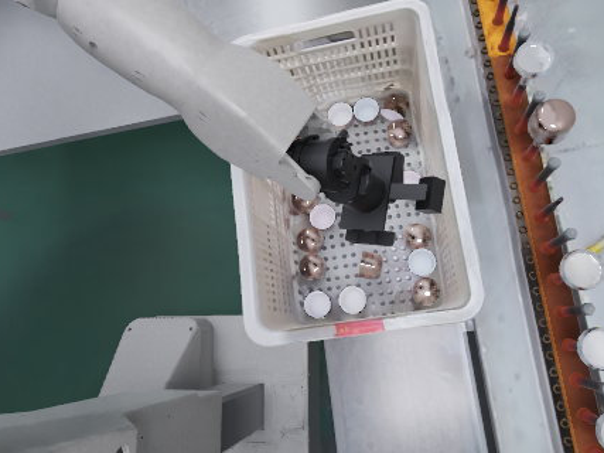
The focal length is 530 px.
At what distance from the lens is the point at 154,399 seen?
2.890ft

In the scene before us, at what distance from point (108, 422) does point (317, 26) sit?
0.685m

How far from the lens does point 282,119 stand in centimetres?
56.2

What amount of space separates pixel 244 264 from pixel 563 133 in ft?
1.621

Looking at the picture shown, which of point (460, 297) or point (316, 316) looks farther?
point (316, 316)

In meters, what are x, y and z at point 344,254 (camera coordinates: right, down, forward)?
(0.089, 0.058, 1.105)

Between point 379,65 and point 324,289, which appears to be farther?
point 324,289

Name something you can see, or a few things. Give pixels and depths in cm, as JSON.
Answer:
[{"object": "cap", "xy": [321, 214], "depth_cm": 112.9}]

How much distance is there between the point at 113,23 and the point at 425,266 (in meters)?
0.747

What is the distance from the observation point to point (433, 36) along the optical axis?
0.846 meters

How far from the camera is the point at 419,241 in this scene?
3.410 ft

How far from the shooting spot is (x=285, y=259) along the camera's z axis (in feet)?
3.349

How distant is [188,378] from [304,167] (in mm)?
959

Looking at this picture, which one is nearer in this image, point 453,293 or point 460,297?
point 460,297

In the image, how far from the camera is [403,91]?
44.24 inches

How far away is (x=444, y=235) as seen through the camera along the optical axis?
90.1 centimetres

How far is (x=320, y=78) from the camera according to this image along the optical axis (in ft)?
3.437

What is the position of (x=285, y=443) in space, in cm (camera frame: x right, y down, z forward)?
(-4.6, 58.8, 142.8)
